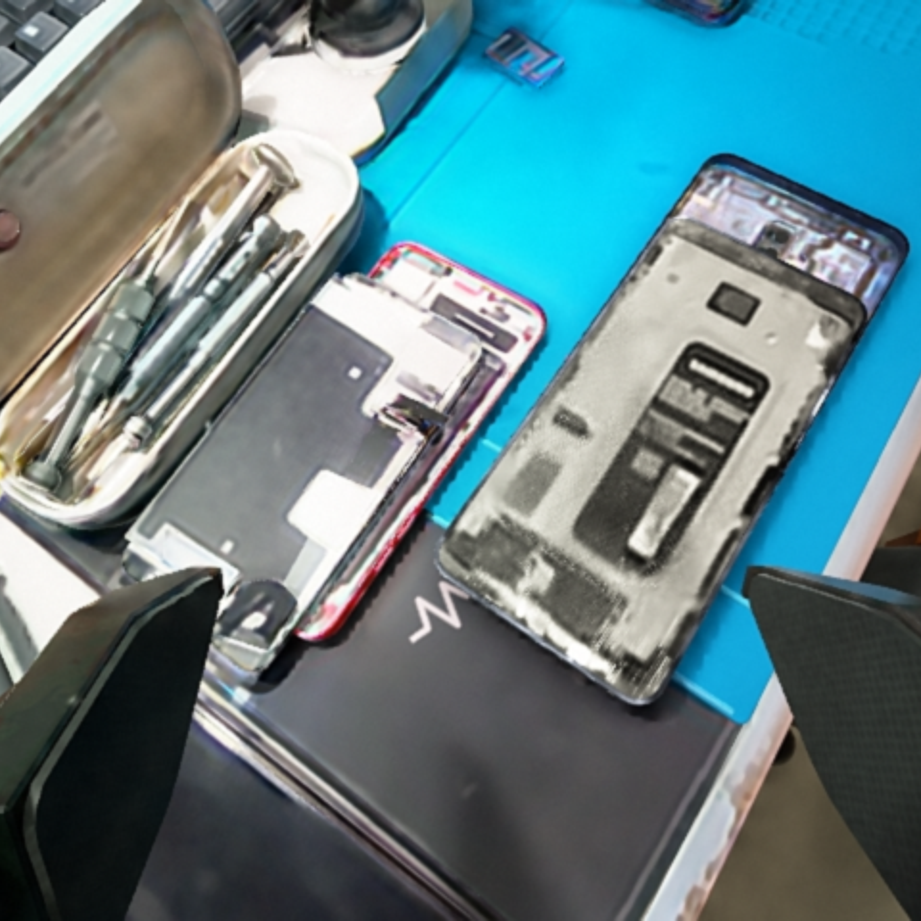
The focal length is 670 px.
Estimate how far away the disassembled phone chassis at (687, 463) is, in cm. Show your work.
Physical size ≈ 7.4 cm
Opposite edges: (558, 374), (760, 513)
Apparent size = sqrt((760 - 558)^2 + (513 - 374)^2) = 245 px
Distance = focal length * physical size / apparent size = 670 * 7.4 / 245 = 20.2 cm
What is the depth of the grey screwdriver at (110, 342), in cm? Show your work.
Physical size ≈ 11.3 cm
Opposite edges: (35, 487), (189, 193)
Apparent size = sqrt((189 - 35)^2 + (487 - 193)^2) = 332 px
Distance = focal length * physical size / apparent size = 670 * 11.3 / 332 = 22.8 cm
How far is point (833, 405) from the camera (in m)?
0.222
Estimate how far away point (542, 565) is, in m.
0.196
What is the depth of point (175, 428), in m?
0.205
